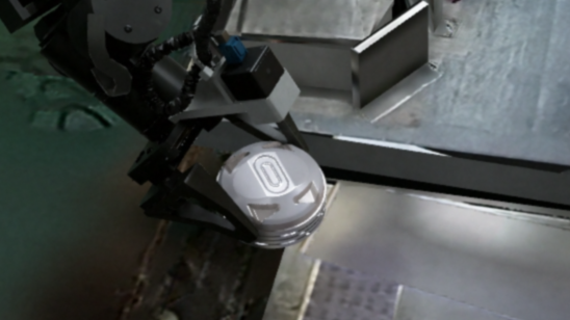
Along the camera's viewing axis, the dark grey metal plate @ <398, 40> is 1.35 m out.
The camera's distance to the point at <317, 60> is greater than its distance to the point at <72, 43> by 0.24 m.
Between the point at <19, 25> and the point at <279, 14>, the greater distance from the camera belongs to the point at <279, 14>.
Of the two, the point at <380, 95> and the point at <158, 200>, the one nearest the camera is the point at <158, 200>.
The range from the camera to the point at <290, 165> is 1.21 m.
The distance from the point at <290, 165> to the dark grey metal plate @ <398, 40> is 0.20 m.
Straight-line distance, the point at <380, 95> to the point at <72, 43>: 0.34 m.
